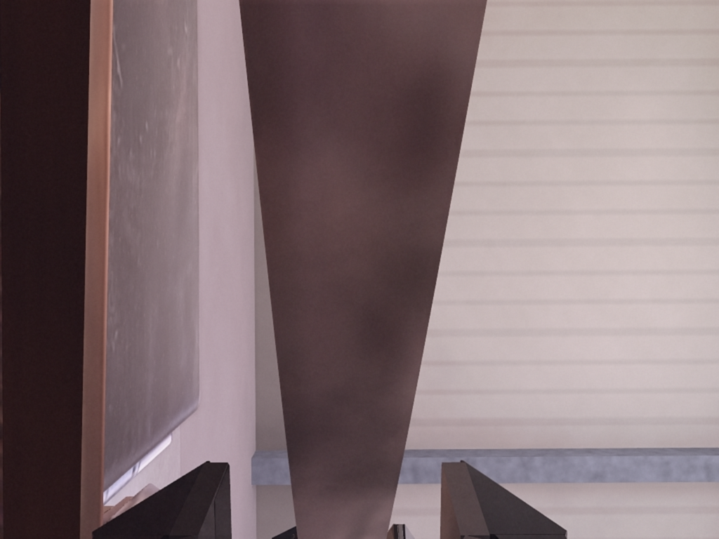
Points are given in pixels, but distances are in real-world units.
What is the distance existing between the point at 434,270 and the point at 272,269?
0.081 ft

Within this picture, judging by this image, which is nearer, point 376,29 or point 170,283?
point 376,29

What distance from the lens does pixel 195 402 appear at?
72.7 cm

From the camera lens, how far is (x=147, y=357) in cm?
56.2

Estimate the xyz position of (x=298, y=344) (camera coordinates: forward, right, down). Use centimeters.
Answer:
(9.4, -0.8, 0.9)

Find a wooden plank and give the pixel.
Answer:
(395, 66)

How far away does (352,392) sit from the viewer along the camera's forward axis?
11.2cm

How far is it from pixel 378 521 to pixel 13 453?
15.7 cm

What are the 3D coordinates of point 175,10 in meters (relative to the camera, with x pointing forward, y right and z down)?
(0.658, -0.160, -0.226)

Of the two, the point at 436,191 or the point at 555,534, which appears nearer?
the point at 436,191

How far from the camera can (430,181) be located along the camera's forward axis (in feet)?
0.270

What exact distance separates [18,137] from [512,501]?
20.6 cm

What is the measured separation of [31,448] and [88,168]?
3.96 inches

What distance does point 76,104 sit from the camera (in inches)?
10.42

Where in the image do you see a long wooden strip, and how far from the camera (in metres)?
[72, 368], 0.265 metres

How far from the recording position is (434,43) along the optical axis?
0.222 ft

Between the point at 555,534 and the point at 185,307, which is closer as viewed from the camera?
the point at 555,534

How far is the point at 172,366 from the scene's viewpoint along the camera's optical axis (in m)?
0.638

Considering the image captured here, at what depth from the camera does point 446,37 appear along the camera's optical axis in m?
0.068
